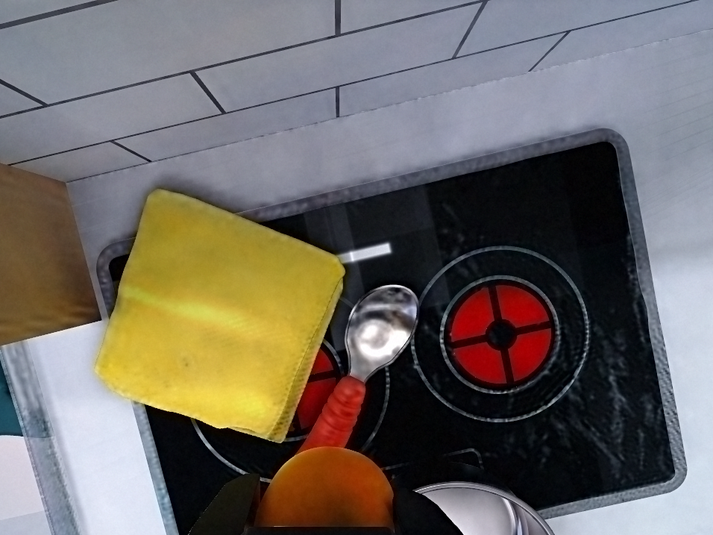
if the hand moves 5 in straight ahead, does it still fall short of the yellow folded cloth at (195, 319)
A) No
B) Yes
A
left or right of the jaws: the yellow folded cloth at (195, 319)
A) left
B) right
A
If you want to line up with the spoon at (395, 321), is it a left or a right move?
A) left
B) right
B
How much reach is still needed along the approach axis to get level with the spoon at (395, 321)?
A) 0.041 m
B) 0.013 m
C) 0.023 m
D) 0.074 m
D
